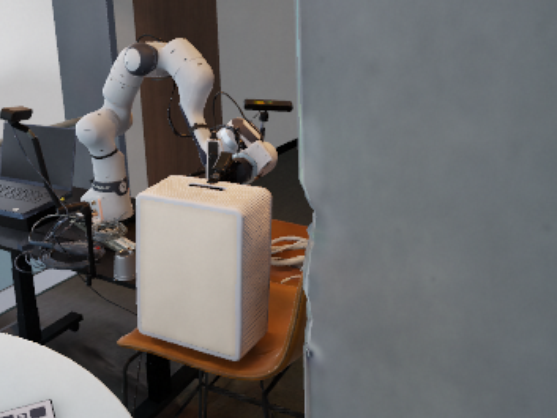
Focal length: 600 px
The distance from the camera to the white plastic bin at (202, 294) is 1.39 m.
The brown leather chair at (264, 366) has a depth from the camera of 1.40 m.
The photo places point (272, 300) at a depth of 1.72 m.
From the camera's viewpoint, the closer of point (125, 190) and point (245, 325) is point (245, 325).
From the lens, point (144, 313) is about 1.47 m away.
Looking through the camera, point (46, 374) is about 0.85 m away.
